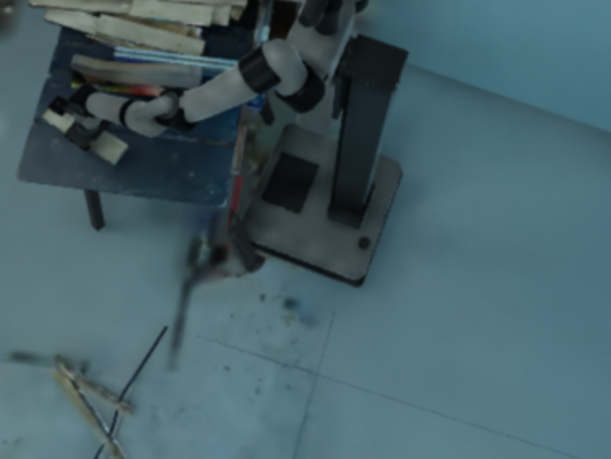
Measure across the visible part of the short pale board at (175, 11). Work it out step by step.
Physical size ≈ 23.9 cm
Edges: (131, 7), (211, 16)
Apparent size = √((211 - 131)² + (16 - 7)²) = 81 px
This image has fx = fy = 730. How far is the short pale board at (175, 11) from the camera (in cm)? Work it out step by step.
Distance = focal length × physical size / apparent size = 730 × 23.9 / 81 = 215.4 cm
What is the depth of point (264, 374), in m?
2.574
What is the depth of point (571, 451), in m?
2.517
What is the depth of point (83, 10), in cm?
217.7
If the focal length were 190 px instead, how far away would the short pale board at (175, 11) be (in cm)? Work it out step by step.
Distance = focal length × physical size / apparent size = 190 × 23.9 / 81 = 56.1 cm
